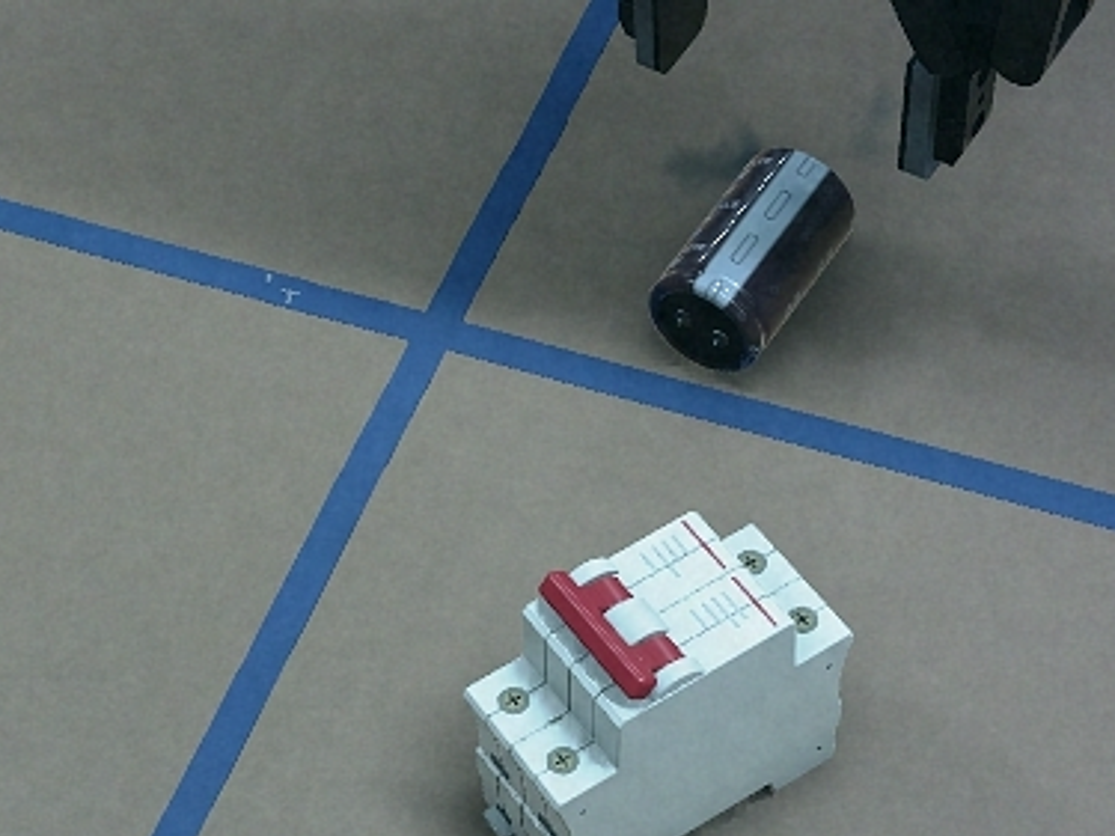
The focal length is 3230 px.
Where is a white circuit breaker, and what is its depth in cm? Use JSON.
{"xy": [613, 647], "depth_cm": 66.2}
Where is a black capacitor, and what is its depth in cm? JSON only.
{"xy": [721, 272], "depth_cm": 77.3}
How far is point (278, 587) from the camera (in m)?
0.772
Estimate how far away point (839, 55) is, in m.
0.851
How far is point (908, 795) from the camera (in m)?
0.721
